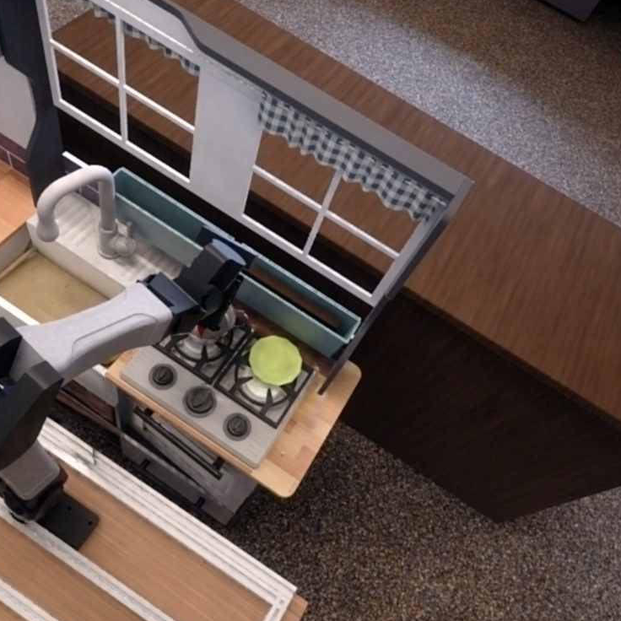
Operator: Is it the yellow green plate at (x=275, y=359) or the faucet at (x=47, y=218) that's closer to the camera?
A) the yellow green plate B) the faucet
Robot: B
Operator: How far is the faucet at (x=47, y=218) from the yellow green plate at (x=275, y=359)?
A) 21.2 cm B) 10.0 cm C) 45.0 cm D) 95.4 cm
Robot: C
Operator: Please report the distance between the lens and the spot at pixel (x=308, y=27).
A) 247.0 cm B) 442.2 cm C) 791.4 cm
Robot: A
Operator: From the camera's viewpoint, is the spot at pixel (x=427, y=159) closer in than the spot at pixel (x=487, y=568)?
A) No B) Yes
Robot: B
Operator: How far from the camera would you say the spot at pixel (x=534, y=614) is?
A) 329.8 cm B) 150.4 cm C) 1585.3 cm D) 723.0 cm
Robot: B
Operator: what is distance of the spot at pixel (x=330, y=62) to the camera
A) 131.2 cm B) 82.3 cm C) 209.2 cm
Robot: A
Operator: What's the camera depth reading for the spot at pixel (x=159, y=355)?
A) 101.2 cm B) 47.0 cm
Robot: A
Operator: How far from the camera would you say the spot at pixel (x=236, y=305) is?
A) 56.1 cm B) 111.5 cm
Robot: B
